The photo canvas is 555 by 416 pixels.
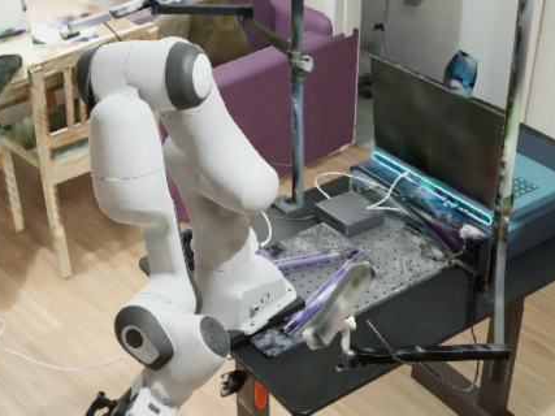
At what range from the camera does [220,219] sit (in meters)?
1.803

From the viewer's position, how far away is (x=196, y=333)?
58.31 inches

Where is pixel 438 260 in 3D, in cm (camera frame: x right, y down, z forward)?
(35.2, 11.5, 210.5)

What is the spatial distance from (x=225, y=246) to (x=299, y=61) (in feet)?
1.677

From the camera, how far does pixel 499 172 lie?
73.85 inches

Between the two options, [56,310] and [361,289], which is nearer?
[361,289]

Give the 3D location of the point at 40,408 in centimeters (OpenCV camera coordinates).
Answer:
(-74.1, 62.9, 301.5)

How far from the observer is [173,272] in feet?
5.202

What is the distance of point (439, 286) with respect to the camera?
209.1cm

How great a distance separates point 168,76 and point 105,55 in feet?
0.378

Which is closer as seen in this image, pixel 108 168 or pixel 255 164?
pixel 108 168

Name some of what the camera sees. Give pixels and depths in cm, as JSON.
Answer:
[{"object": "laptop", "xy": [407, 116], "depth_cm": 221.4}, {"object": "small computer", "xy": [342, 213], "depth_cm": 224.3}]

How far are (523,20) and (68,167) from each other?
2105 mm

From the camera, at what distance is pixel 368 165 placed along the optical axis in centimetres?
236.2

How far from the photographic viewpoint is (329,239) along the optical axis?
222.5 cm

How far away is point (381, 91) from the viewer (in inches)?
88.65

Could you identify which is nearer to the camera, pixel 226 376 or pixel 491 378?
pixel 491 378

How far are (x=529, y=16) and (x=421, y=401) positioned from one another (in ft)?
5.407
